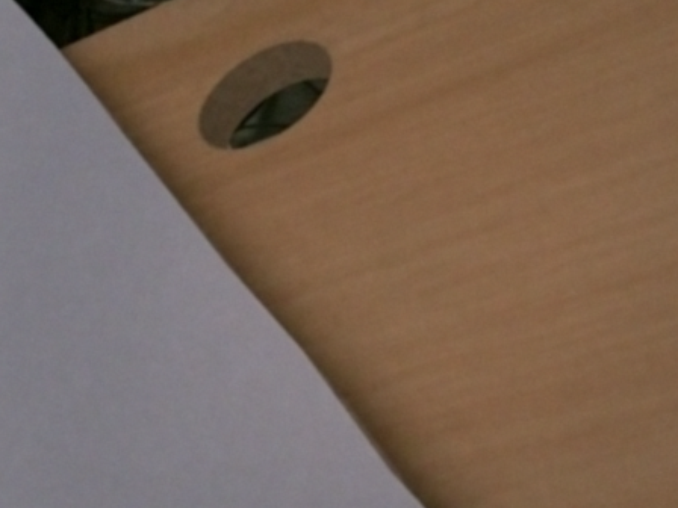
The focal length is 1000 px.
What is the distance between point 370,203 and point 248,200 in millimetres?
44

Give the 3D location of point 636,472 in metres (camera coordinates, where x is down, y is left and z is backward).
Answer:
(0.043, -0.058, -0.193)

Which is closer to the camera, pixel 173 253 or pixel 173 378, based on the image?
pixel 173 378

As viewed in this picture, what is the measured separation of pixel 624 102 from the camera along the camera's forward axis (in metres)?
0.258

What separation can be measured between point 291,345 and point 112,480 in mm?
49

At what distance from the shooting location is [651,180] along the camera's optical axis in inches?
9.35

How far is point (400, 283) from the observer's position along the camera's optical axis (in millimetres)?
254

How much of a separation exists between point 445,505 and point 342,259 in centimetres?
8.3

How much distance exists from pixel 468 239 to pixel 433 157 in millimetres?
35

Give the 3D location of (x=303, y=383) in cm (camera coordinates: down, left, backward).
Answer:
(2.8, 0.8, -21.7)

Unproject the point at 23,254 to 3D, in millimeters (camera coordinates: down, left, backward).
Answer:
(0, 92, -299)

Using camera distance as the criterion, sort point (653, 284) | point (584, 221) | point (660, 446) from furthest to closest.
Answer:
point (584, 221) → point (653, 284) → point (660, 446)

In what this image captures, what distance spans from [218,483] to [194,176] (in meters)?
0.138

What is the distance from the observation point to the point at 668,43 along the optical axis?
264 mm

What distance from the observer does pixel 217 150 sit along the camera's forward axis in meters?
0.329

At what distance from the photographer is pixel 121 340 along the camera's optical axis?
0.254m

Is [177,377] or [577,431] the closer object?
[577,431]

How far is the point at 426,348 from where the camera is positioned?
0.777 ft

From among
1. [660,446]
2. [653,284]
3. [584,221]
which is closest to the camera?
[660,446]

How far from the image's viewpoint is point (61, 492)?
9.04 inches

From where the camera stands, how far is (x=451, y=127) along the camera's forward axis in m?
0.283

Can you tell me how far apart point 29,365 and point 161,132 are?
0.114 m

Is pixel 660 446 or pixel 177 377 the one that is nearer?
pixel 660 446
